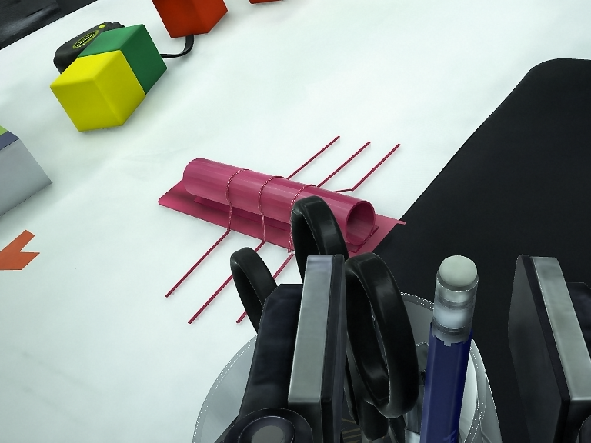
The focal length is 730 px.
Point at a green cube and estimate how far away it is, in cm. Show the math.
Pixel: (149, 60)
Endpoints: (99, 35), (165, 70)
Span in pixels = √((165 - 99)² + (70 - 35)²) = 75 px
Real span ≈ 6.7 cm
Distance = focal length · real span / span in pixels = 730 · 6.7 / 75 = 65.2 cm
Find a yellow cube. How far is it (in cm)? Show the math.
Pixel: (88, 78)
Endpoints: (67, 113), (132, 70)
Span in pixels = √((132 - 67)² + (113 - 70)²) = 78 px
Real span ≈ 6.8 cm
Distance = focal length · real span / span in pixels = 730 · 6.8 / 78 = 63.6 cm
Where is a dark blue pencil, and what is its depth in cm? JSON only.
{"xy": [463, 289], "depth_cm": 12.4}
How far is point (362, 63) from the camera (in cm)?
60.3
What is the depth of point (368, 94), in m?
0.56
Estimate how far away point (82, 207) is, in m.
0.55
